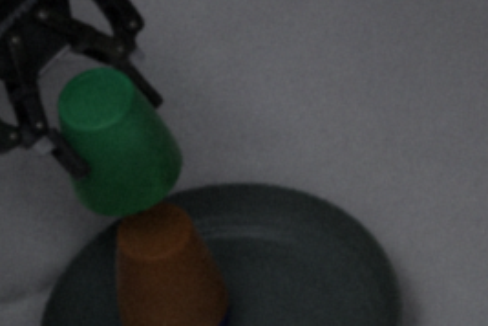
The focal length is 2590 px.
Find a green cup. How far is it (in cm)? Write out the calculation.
Location: (108, 112)
Endpoints: (100, 67), (136, 212)
Size in pixels = sqrt((136 - 100)^2 + (212 - 67)^2) = 149 px
Physical size ≈ 9.9 cm
Depth = focal length * physical size / size in pixels = 2590 * 9.9 / 149 = 172.1 cm
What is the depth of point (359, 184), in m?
1.866
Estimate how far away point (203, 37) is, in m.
1.992
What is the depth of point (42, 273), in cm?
185.0
